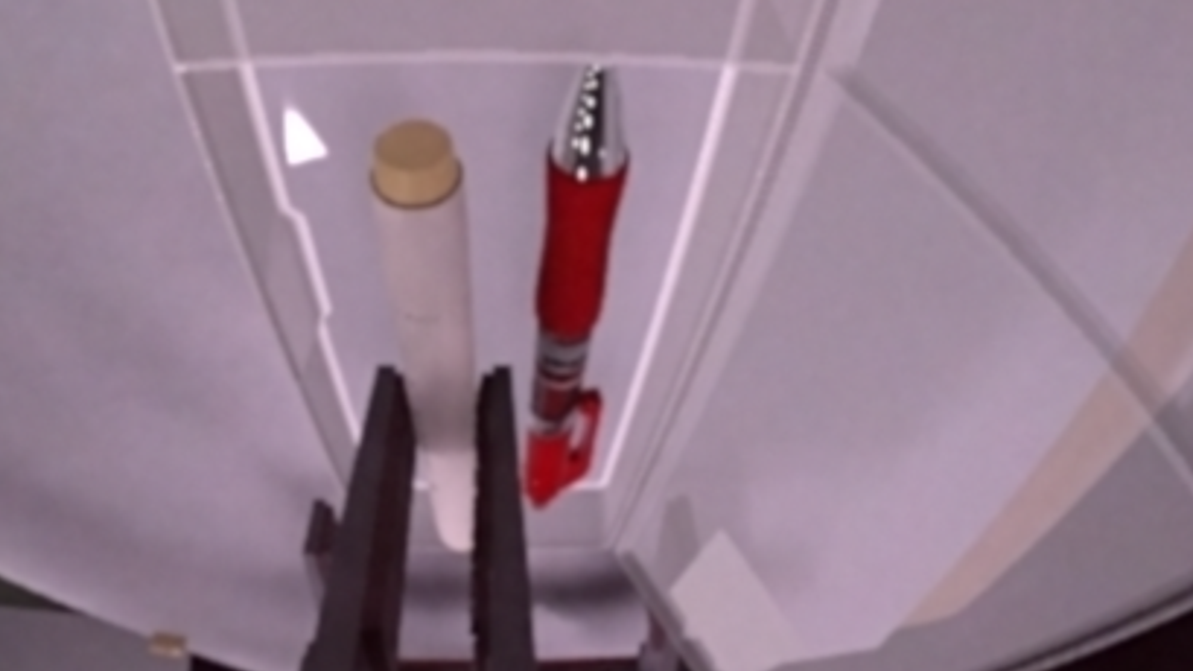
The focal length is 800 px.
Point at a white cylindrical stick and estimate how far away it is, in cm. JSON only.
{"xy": [412, 156], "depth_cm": 8.9}
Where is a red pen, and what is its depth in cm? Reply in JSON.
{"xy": [587, 170], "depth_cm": 10.2}
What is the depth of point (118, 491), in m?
0.243
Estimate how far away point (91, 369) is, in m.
0.174
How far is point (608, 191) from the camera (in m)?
0.105
